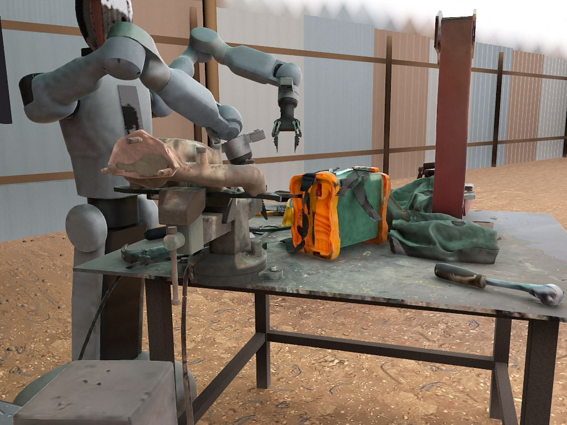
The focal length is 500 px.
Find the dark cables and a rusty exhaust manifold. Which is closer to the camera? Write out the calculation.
Dark cables: pixel (184, 301), depth ≈ 112.1 cm
Rusty exhaust manifold: pixel (135, 149), depth ≈ 85.7 cm
Comparison: 85.7 < 112.1
Closer: rusty exhaust manifold
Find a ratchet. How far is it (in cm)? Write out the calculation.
Position in the image: (553, 297)
Endpoints: (435, 265), (563, 298)
Span in the image = √((563 - 435)² + (298 - 265)²) = 132 px
Real span ≈ 25.3 cm
Depth = focal length · real span / span in the image = 500 · 25.3 / 132 = 95.8 cm
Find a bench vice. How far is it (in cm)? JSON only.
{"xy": [211, 221], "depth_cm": 101.8}
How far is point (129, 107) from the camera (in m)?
1.472
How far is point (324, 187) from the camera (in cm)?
123.4
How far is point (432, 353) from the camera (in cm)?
190.3
